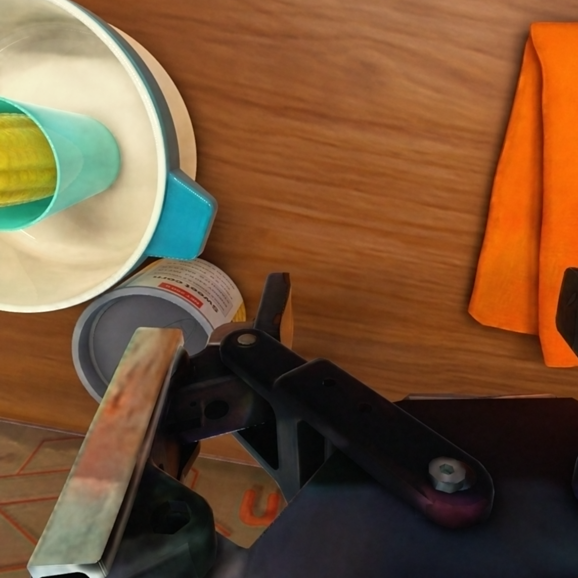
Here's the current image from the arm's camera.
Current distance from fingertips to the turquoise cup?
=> Around 14.3 cm, I'd say.
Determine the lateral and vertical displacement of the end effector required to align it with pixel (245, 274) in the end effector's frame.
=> Shift 7.5 cm left and 3.4 cm down.
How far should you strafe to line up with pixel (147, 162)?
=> Just about 12.0 cm left.
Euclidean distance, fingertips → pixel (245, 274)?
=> Something like 11.4 cm.
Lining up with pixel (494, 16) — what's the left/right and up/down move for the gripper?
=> About 4.2 cm right and 8.7 cm up.
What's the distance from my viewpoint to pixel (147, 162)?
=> Roughly 24.2 cm from the viewpoint.
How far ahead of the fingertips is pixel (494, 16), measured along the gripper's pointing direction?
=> 9.4 cm or so.
